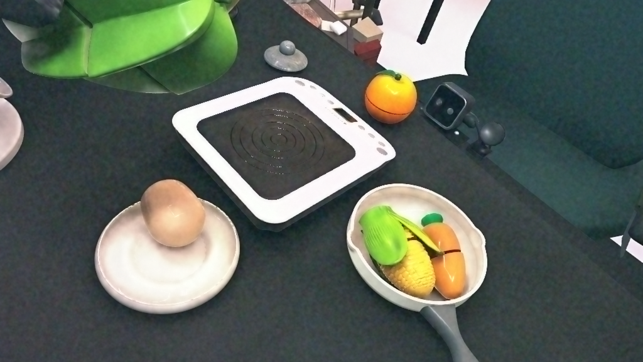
Need to know if the stove located at column 264, row 156 is further from the camera than the gray lid located at column 288, row 56. True or false? False
Estimate the real-world distance between the gray lid located at column 288, row 56 and the orange located at column 404, row 93. Roughly is fine. Reply in plain English. 16 centimeters or so.
The orange located at column 404, row 93 is less than 30 centimeters from camera, true? True or false? False
what is distance of the point at column 406, row 268 to the camera
Roughly is fine. Reply in plain English. Maybe 31 centimeters.
Measure the straight-line distance from the point at column 304, row 319 to the stove located at column 264, row 156. Roughly is fine. Reply in plain English. That's roughly 14 centimeters.
What's the depth to the point at column 82, row 293? Roughly is fine. Reply in plain English. 29 centimeters.
Estimate the distance from the camera to the point at column 304, row 319. Roughly is fine. Reply in plain English. Estimated at 31 centimeters.
Which object, the point at column 185, row 116 or the point at column 189, row 264, has more distance to the camera? Reply in plain English. The point at column 185, row 116 is deeper.
